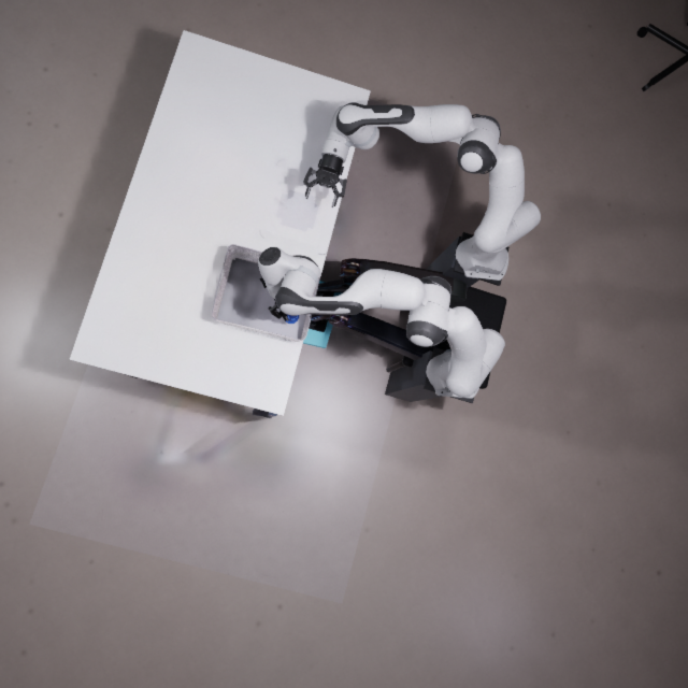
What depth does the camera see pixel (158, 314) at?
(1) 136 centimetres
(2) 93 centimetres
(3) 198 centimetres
3
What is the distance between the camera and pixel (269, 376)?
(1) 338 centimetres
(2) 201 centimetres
2
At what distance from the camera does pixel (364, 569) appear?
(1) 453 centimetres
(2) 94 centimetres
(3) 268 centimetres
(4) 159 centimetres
3
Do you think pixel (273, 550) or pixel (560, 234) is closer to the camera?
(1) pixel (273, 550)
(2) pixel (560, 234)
1
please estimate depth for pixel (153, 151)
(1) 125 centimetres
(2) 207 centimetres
2
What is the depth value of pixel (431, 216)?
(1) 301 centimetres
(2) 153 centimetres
1
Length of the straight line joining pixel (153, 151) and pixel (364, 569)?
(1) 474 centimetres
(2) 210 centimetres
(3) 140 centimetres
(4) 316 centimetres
2
